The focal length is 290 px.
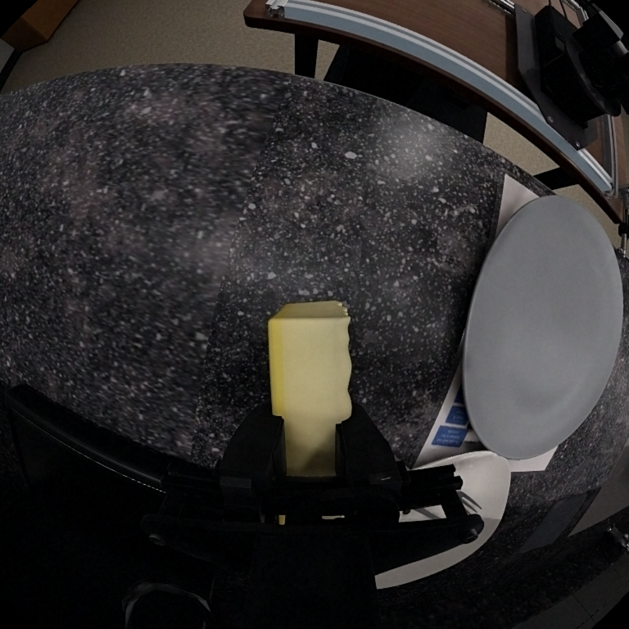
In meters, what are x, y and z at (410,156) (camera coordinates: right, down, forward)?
(0.074, -0.122, 0.190)

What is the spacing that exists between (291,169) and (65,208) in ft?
0.675

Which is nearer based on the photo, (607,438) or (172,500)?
(172,500)

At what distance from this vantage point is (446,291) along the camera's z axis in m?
0.207

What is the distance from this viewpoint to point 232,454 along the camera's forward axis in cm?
7.9

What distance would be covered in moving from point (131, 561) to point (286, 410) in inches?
11.67

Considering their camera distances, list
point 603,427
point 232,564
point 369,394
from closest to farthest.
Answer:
1. point 232,564
2. point 369,394
3. point 603,427

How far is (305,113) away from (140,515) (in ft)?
1.204

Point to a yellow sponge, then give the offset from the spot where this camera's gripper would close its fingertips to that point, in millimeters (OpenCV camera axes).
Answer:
[297,345], offset (-4, -37, -24)

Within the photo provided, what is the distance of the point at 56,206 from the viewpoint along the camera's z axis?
175mm

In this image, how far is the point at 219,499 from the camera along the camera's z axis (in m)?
0.079

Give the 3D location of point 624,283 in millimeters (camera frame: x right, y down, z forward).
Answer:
(412, -41, 222)

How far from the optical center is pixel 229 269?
19.5cm

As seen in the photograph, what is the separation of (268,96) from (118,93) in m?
0.147

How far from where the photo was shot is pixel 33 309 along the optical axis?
0.610ft

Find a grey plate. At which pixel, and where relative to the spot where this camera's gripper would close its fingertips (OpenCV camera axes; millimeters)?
(563,270), offset (243, -90, 82)

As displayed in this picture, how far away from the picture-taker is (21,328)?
7.37 inches

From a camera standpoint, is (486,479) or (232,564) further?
(486,479)

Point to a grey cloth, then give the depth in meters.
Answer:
(558, 520), 0.275 meters

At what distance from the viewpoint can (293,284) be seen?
199mm
